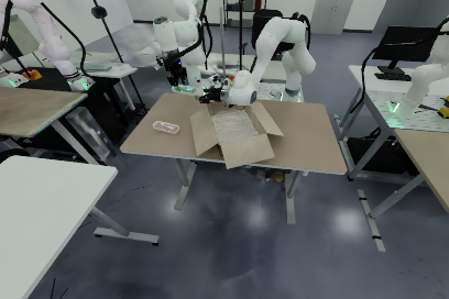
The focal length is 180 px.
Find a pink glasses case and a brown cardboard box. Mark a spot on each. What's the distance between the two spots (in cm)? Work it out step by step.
Pink glasses case: pixel (168, 129), depth: about 103.5 cm
Brown cardboard box: pixel (237, 153), depth: about 85.1 cm
Offset in the image plane: about 42.1 cm
Depth offset = 103.5 - 85.1 = 18.4 cm
Straight-line distance = sqrt(offset in the image plane^2 + depth offset^2) = sqrt(42.1^2 + 18.4^2) = 45.9 cm
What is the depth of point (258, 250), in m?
1.417
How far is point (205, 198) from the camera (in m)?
1.719
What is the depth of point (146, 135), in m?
1.039
